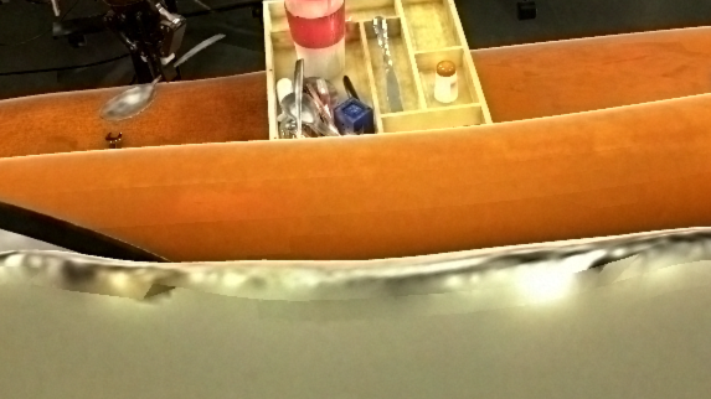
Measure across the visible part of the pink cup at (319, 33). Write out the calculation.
Actual span ≈ 7.7 cm
Edge pixels: (291, 35), (344, 33)
Apparent span = √((344 - 291)² + (35 - 33)²) = 53 px
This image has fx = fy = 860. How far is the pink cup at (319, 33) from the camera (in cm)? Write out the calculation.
Depth = focal length · actual span / apparent span = 860 · 7.7 / 53 = 124.9 cm
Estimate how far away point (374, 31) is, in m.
1.35
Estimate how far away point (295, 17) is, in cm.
121.0
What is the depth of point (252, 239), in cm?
70.3
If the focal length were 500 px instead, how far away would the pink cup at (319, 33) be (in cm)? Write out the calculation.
Depth = focal length · actual span / apparent span = 500 · 7.7 / 53 = 72.6 cm
